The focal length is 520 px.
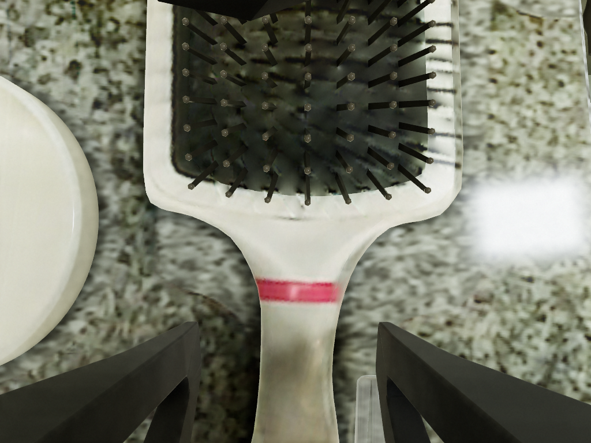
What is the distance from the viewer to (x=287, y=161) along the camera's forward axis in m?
0.132

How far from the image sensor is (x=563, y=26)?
0.150 metres

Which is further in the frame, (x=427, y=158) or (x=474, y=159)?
(x=474, y=159)

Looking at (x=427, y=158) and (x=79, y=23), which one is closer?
(x=427, y=158)

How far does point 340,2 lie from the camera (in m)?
0.132

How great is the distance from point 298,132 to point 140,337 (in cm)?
7.1

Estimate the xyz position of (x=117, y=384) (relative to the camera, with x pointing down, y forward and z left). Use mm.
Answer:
(23, 75, 26)

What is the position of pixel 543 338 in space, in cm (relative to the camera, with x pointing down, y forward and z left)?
(3.3, 14.5, -6.9)

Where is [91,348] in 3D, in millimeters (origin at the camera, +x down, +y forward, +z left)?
(35, 145, 57)

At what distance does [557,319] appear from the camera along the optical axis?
145 millimetres

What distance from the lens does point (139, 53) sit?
150 mm

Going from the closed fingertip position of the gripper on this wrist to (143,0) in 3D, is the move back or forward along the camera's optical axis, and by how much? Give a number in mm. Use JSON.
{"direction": "forward", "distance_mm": 22}

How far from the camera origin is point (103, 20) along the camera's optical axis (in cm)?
15.1

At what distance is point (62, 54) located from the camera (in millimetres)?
150

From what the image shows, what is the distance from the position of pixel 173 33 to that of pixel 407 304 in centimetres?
9.7

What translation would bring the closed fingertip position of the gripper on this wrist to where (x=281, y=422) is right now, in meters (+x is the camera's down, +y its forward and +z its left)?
(0.020, 0.001, 0.002)

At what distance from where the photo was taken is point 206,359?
0.144m

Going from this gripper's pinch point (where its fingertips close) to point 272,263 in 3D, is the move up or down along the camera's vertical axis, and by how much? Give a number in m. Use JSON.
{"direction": "up", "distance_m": 0.020}

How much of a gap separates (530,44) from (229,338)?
120 mm

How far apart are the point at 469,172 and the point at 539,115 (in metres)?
0.026

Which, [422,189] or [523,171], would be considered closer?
[422,189]

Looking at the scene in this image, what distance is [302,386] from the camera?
13.1cm

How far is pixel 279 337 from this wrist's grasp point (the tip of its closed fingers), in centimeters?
0.4

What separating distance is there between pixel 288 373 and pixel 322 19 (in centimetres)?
9.0

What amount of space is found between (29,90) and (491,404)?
0.144m
